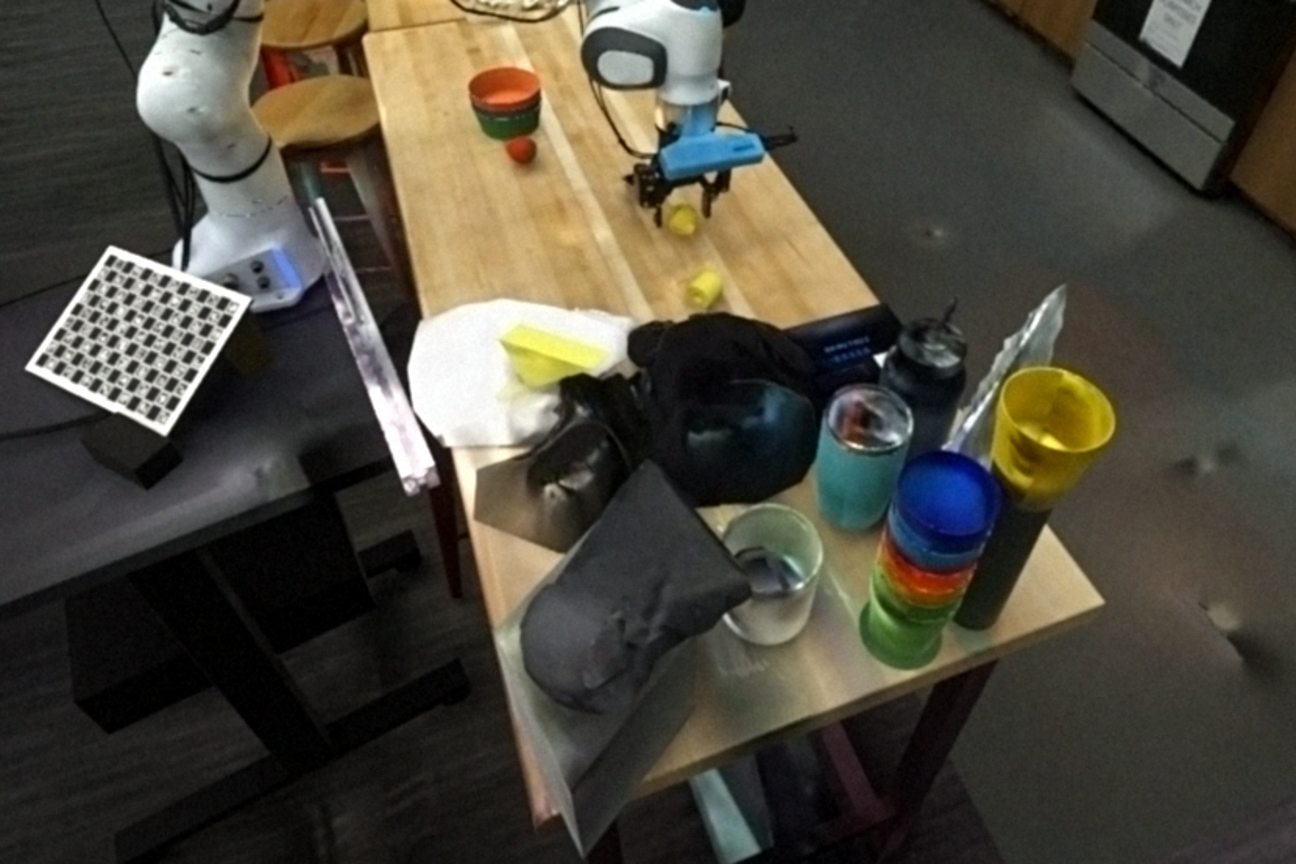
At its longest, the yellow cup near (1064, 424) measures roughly 4.7 in.
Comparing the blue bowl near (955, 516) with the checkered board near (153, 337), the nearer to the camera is the blue bowl.
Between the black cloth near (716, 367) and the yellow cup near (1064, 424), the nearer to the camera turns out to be the yellow cup.
